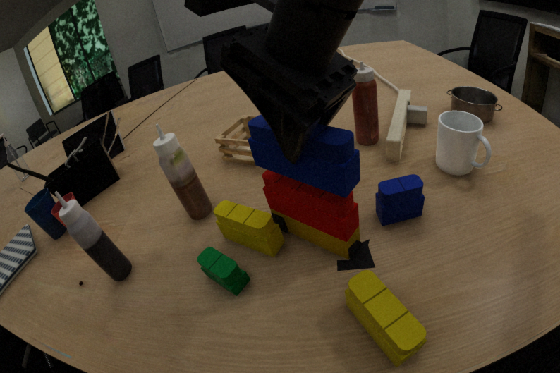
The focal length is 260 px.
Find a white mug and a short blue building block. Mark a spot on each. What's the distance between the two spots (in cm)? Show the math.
White mug: pixel (461, 143), depth ≈ 36.1 cm
Short blue building block: pixel (396, 206), depth ≈ 33.3 cm
Gap in the image plane ≈ 15.4 cm
Depth gap = 36.1 - 33.3 = 2.8 cm
Total distance = √(gap in the image plane² + depth gap²) = √(15.4² + 2.8²) = 15.7 cm
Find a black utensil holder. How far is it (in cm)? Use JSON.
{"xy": [92, 167], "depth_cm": 54.2}
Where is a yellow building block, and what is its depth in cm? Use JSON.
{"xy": [406, 333], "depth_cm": 18.3}
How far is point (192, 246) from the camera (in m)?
0.38
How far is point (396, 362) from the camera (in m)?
0.19
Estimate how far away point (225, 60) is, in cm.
19.9
